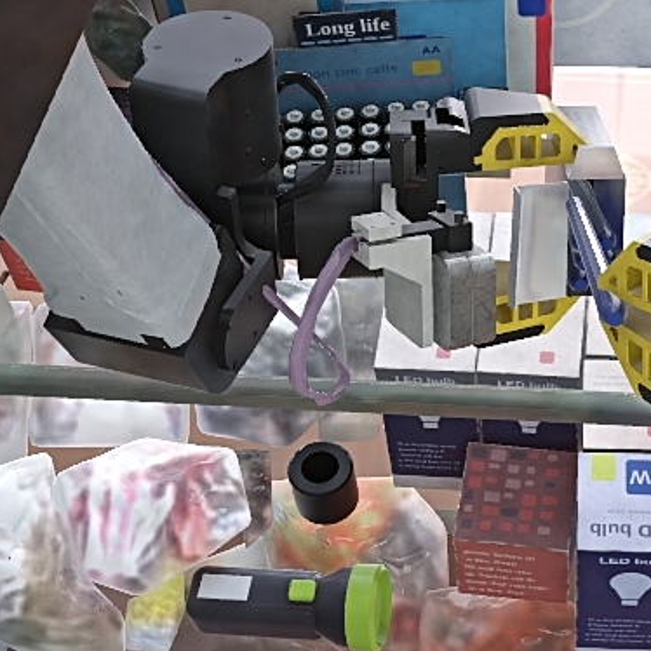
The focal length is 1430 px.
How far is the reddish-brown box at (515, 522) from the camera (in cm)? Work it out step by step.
Physical size ≈ 11.6 cm
Opposite edges: (508, 598), (523, 447)
Size in pixels = √((523 - 508)² + (598 - 447)²) = 152 px
Distance = focal length · physical size / size in pixels = 1430 · 11.6 / 152 = 109.1 cm
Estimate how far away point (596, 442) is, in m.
0.97
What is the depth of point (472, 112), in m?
0.66
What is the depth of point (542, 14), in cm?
80.8
